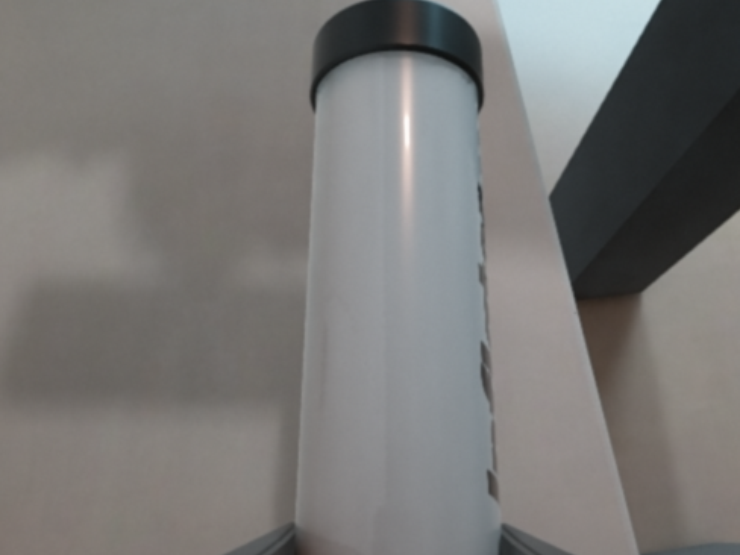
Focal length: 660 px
Between the spot at (176, 442) and the air pump near (363, 476), the nearer to the camera turns out to be the air pump near (363, 476).
The depth of the spot at (628, 122) is 696 millimetres.
Measured from the camera, the farther of the spot at (699, 540) and the spot at (129, 53) is the spot at (699, 540).
The estimated depth of the spot at (604, 275) from the camera is 906 millimetres.
Measured point to point, the air pump near (363, 476) and the spot at (129, 53) are 186 millimetres apart.
From the viewpoint, the spot at (253, 294) is farther than the spot at (528, 540) by approximately 101 millimetres.
